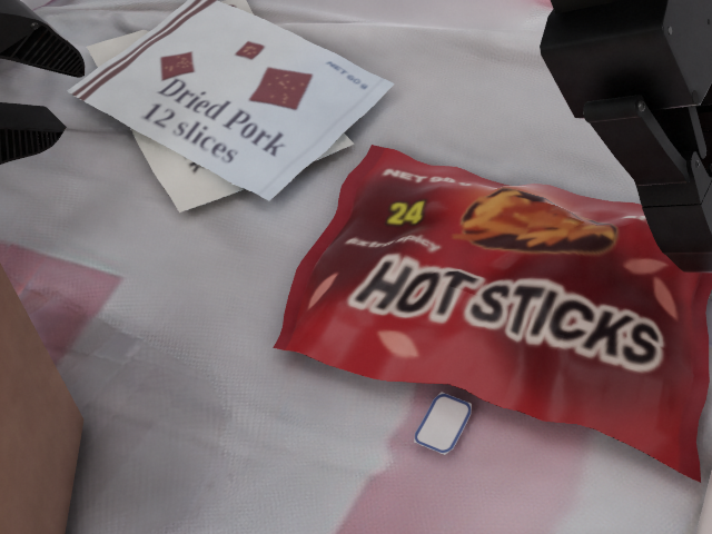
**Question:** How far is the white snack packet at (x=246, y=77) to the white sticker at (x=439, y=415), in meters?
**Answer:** 0.266 m

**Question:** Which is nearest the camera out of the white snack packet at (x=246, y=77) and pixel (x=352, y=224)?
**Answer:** Pixel (x=352, y=224)

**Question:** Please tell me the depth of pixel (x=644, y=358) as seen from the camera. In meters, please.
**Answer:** 0.460 m

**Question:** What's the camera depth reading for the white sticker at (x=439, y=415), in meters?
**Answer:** 0.482 m

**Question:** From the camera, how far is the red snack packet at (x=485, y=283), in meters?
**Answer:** 0.492 m

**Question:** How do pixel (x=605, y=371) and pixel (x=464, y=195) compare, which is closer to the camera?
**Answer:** Pixel (x=605, y=371)

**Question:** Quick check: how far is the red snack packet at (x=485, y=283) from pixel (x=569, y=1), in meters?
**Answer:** 0.151 m

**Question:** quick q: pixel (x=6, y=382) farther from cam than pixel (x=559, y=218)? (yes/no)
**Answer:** No

